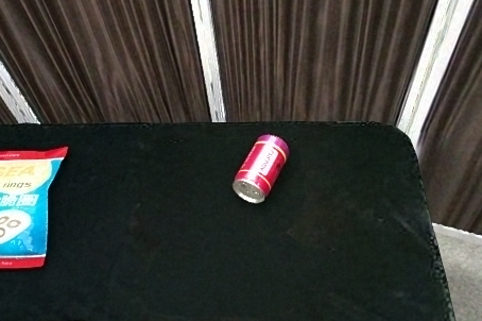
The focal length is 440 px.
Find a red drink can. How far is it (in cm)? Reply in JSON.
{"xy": [262, 173], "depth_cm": 59.9}
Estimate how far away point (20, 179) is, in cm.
64.6
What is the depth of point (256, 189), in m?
0.603
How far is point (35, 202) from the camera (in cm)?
63.2
